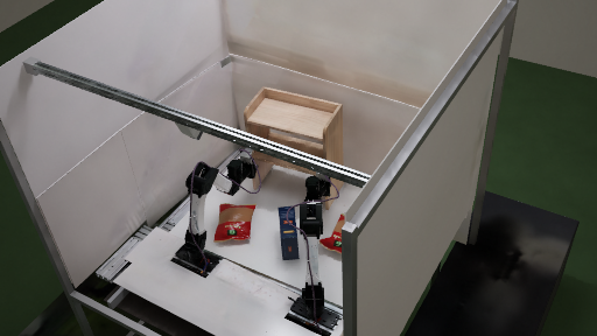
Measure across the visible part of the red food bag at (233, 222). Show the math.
Actual span ≈ 14.9 cm
Opposite edges: (219, 220), (250, 225)
Span in the image = √((250 − 219)² + (225 − 220)²) = 31 px
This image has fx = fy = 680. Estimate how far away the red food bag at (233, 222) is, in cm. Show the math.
Distance = focal length × actual span ÷ span in the image = 680 × 14.9 ÷ 31 = 326.8 cm
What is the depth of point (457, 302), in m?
3.11
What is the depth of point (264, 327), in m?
2.74
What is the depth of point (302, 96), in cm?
308.9
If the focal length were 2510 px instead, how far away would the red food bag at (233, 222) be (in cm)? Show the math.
Distance = focal length × actual span ÷ span in the image = 2510 × 14.9 ÷ 31 = 1206.4 cm
